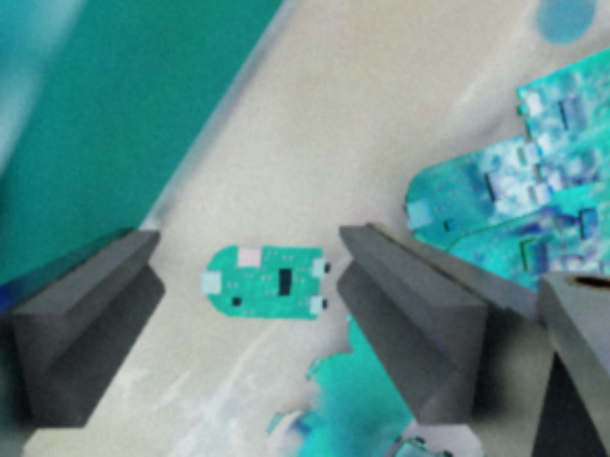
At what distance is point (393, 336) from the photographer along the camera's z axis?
0.077 meters

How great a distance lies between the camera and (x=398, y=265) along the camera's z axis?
0.251 ft

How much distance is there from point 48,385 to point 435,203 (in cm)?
11.1

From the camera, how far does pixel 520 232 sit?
0.129 meters

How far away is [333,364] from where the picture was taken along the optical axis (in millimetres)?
129

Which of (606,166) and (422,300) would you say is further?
(606,166)

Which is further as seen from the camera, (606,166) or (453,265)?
(606,166)

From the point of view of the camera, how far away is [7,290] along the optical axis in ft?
0.181

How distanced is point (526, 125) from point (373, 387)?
0.093 meters

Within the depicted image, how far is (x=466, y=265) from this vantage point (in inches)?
2.93

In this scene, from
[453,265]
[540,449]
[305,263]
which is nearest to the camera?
[540,449]

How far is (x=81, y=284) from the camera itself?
0.061 meters

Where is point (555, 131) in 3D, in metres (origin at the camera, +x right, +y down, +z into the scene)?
(0.072, -0.026, 0.135)

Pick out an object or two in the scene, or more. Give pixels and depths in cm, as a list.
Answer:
- green circuit board (232, 271): 12.6 cm

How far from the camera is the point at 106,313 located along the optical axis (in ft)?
0.246

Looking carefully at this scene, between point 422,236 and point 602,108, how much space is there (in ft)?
0.207

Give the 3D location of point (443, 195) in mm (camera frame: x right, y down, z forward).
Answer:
(39, -8, 128)

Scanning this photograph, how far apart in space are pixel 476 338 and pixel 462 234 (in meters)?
0.074
